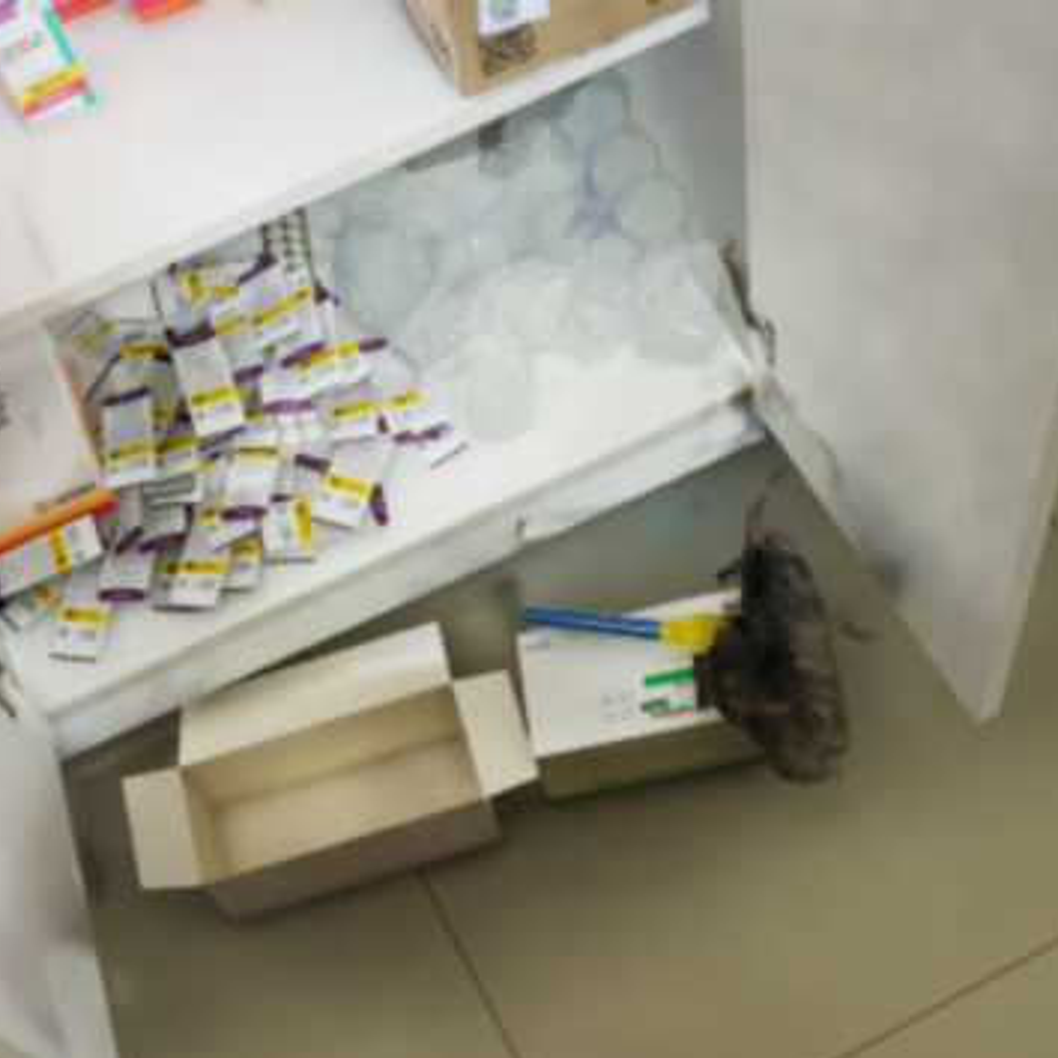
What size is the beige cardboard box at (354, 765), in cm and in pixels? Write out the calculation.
Actual size ~ 31.6 cm
Edge pixels: (131, 834), (520, 714)
Size in the image = sqrt((520 - 131)**2 + (834 - 714)**2) = 407 px
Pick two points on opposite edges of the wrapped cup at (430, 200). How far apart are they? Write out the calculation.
Actual size ~ 7.2 cm
Edge pixels: (390, 215), (474, 186)
Size in the image = sqrt((474 - 390)**2 + (215 - 186)**2) = 89 px
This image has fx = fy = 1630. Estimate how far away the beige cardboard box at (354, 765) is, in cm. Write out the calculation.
Depth = focal length * actual size / size in the image = 1630 * 31.6 / 407 = 126.6 cm
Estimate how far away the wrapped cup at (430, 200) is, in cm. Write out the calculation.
Depth = focal length * actual size / size in the image = 1630 * 7.2 / 89 = 131.9 cm
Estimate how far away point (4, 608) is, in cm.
131.3
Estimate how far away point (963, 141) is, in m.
0.785
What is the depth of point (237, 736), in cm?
130.8
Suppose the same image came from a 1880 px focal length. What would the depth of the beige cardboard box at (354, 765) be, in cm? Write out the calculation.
Depth = focal length * actual size / size in the image = 1880 * 31.6 / 407 = 146.0 cm
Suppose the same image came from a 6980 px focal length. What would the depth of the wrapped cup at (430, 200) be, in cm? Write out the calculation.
Depth = focal length * actual size / size in the image = 6980 * 7.2 / 89 = 564.7 cm
